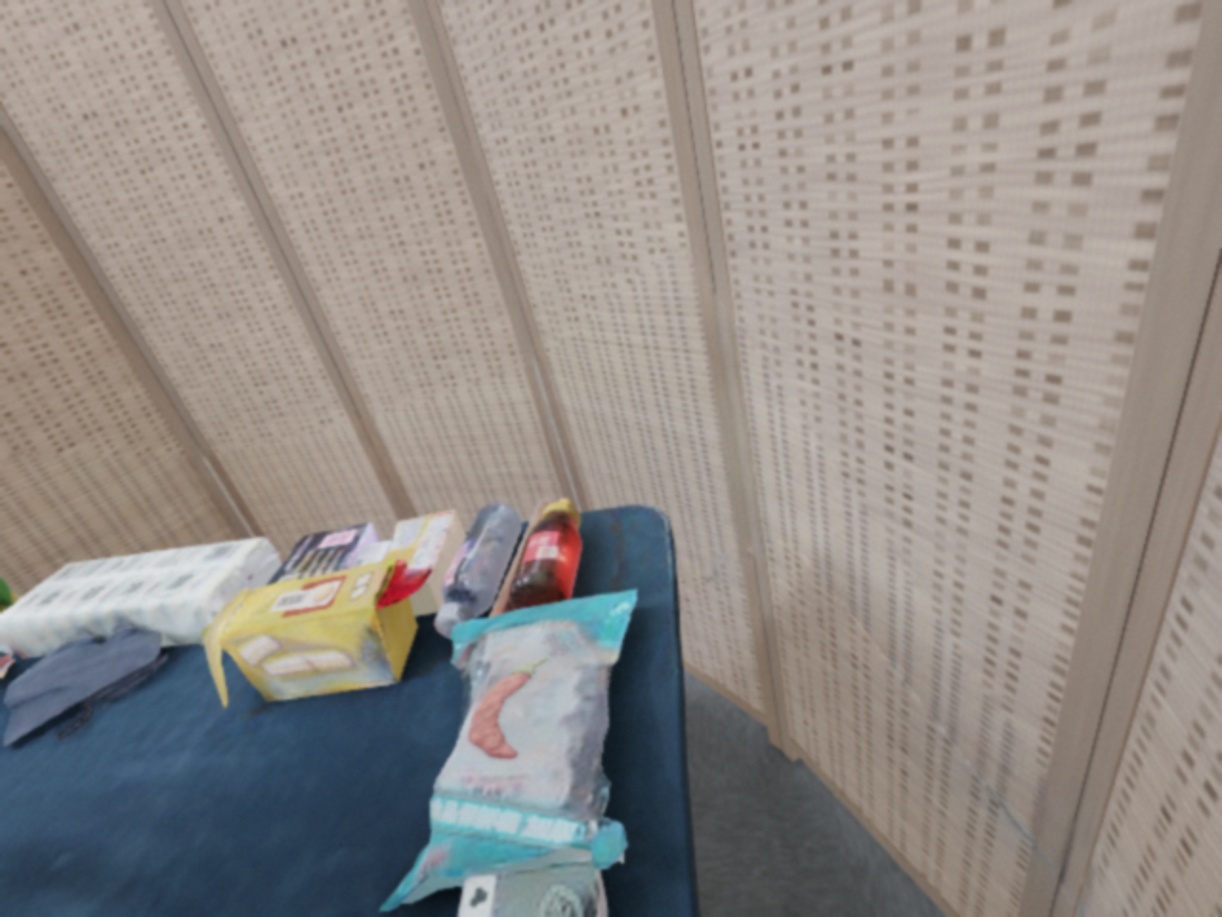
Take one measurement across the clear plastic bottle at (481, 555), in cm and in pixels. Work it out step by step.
True size ≈ 5.3 cm
Edge pixels: (460, 547), (507, 567)
Apparent size = √((507 - 460)² + (567 - 547)²) = 51 px
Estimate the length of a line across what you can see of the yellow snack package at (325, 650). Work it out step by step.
True size ≈ 10.8 cm
Edge pixels: (310, 577), (334, 691)
Apparent size = √((334 - 310)² + (691 - 577)²) = 116 px
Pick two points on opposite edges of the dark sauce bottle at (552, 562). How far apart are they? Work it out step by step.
True size ≈ 5.4 cm
Edge pixels: (521, 556), (576, 568)
Apparent size = √((576 - 521)² + (568 - 556)²) = 56 px
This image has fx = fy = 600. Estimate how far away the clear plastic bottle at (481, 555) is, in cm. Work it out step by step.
Distance from the camera = focal length × true size / apparent size = 600 × 5.3 / 51 = 62.4 cm
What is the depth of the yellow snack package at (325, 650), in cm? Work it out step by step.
Distance from the camera = focal length × true size / apparent size = 600 × 10.8 / 116 = 55.9 cm
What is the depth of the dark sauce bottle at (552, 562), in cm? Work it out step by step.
Distance from the camera = focal length × true size / apparent size = 600 × 5.4 / 56 = 57.9 cm
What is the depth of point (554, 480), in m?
1.38
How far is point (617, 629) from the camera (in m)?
0.50
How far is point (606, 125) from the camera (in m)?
0.79
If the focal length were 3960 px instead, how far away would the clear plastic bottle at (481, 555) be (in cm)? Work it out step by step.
Distance from the camera = focal length × true size / apparent size = 3960 × 5.3 / 51 = 411.5 cm
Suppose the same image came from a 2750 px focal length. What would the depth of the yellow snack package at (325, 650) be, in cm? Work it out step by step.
Distance from the camera = focal length × true size / apparent size = 2750 × 10.8 / 116 = 256.0 cm
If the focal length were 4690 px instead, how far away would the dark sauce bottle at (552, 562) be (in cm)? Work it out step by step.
Distance from the camera = focal length × true size / apparent size = 4690 × 5.4 / 56 = 452.2 cm
